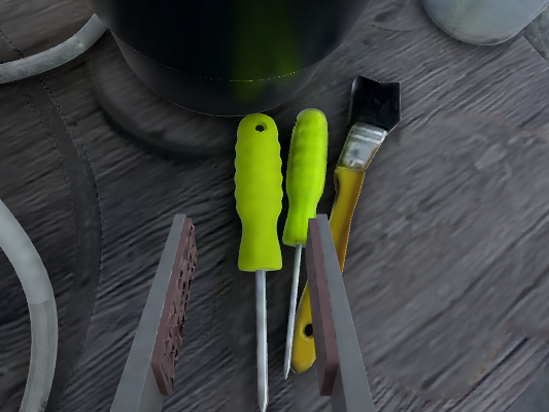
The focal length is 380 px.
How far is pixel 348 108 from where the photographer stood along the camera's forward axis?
0.785 feet

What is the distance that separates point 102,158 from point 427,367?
20.5cm

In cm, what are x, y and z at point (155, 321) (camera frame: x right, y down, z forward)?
(-3.2, 3.1, 10.2)

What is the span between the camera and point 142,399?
8.8 centimetres

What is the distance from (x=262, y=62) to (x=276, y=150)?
0.051 metres

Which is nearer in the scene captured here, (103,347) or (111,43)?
(103,347)

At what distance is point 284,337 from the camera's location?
0.638 ft

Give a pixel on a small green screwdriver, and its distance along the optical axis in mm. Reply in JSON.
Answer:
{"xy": [313, 170], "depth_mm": 200}

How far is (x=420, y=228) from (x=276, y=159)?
9.6cm

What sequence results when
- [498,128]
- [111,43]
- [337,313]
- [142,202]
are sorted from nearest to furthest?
[337,313] < [142,202] < [111,43] < [498,128]

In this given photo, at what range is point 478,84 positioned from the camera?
26.3 cm

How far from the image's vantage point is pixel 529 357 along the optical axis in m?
0.215

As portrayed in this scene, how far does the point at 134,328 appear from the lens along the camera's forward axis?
0.183 meters

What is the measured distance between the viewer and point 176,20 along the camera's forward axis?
135 millimetres

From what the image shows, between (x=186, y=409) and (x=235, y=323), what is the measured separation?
0.044m

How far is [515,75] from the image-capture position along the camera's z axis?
271 millimetres

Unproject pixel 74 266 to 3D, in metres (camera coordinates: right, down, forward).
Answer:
(-0.098, 0.030, 0.186)

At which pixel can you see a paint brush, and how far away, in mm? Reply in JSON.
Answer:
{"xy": [383, 105], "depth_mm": 231}

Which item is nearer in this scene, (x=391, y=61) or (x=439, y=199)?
(x=439, y=199)
